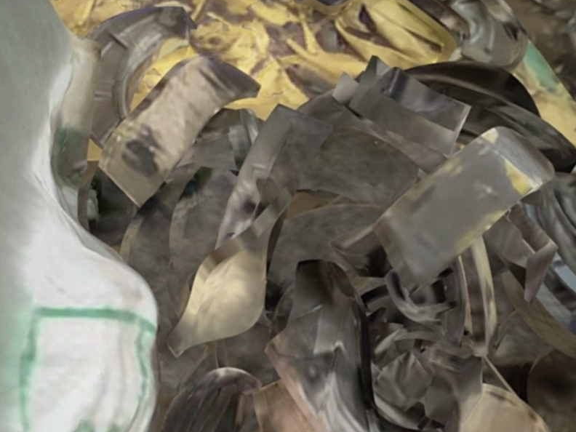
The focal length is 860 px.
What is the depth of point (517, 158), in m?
0.381
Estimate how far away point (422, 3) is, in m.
0.607
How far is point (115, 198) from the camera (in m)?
0.498
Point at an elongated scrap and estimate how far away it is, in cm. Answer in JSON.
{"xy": [244, 241], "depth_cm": 32.1}
